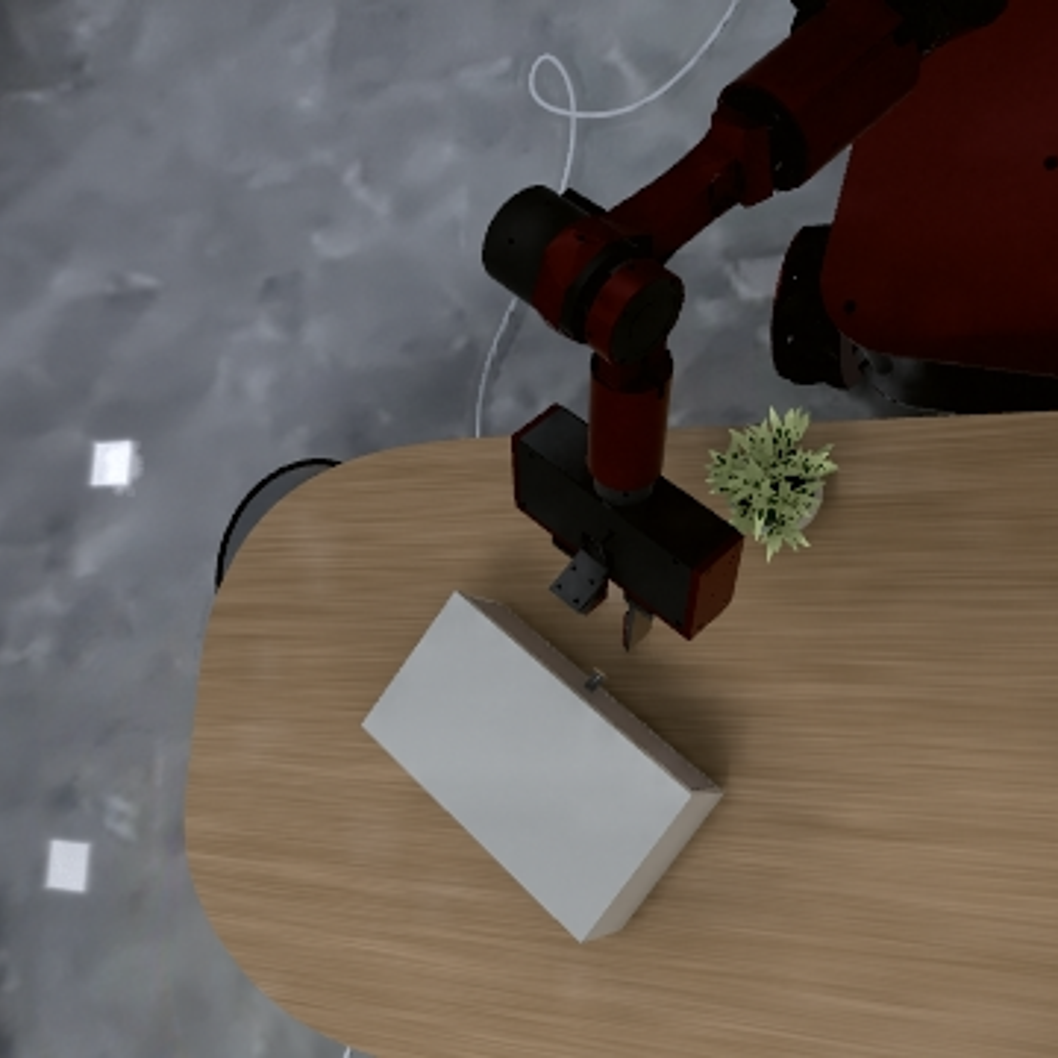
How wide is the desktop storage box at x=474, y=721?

14.8 cm, roughly.

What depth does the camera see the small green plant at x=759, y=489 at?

86.3 cm, roughly.

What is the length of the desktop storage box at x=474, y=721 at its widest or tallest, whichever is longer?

Roughly 25.7 cm at its longest.

